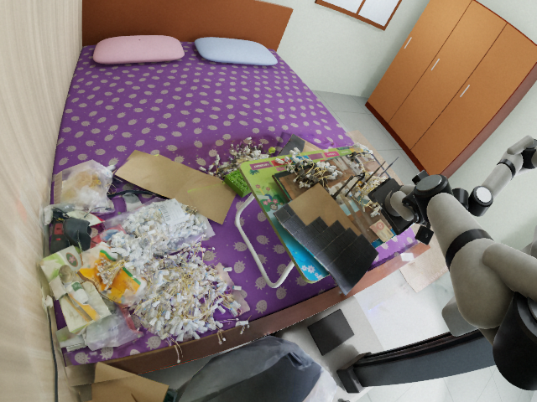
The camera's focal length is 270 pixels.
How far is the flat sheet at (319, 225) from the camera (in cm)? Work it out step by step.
Real span ≈ 26.8 cm
Edge pixels: (295, 198), (363, 275)
Span in pixels = √((363 − 295)² + (275 − 198)²) = 103 px
Distance from the camera = focal length × real span ÷ span in pixels = 270 × 26.8 ÷ 103 = 70.3 cm
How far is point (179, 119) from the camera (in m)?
1.16
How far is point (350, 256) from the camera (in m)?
0.65
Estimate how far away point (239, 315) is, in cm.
75.5
